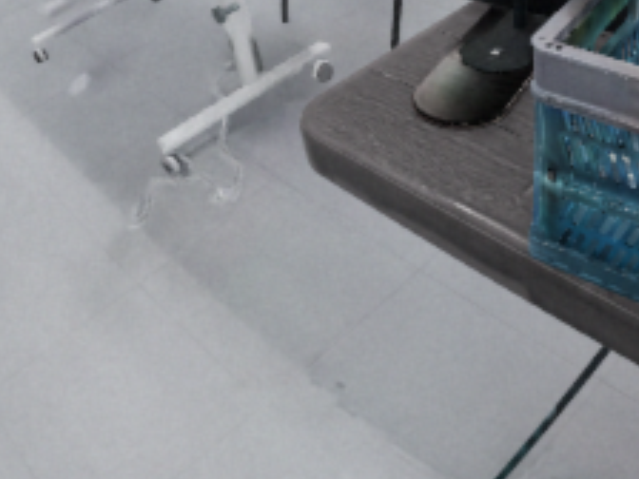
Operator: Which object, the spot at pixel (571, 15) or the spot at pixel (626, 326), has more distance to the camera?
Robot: the spot at pixel (626, 326)
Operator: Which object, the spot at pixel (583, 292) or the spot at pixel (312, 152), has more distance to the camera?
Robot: the spot at pixel (312, 152)
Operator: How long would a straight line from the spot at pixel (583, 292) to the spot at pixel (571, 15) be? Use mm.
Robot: ~164 mm
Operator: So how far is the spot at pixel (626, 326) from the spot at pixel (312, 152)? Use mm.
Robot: ~276 mm
